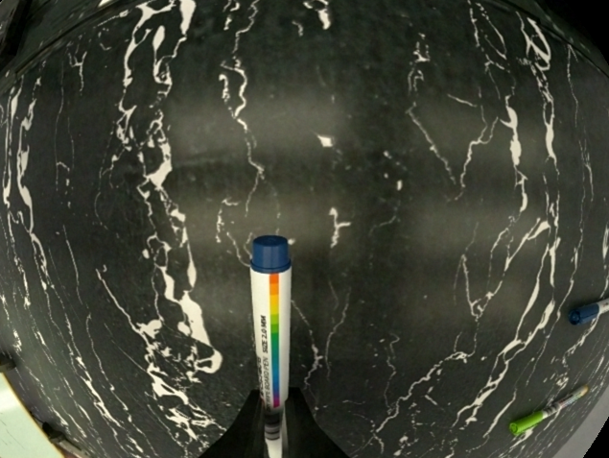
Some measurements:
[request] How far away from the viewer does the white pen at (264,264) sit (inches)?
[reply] 2.4
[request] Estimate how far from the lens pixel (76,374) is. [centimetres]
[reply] 13.5
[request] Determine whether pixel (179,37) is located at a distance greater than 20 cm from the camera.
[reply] no
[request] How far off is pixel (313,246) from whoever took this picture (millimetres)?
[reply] 105
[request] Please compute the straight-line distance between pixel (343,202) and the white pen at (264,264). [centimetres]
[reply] 5.2
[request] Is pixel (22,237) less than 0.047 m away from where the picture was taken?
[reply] no
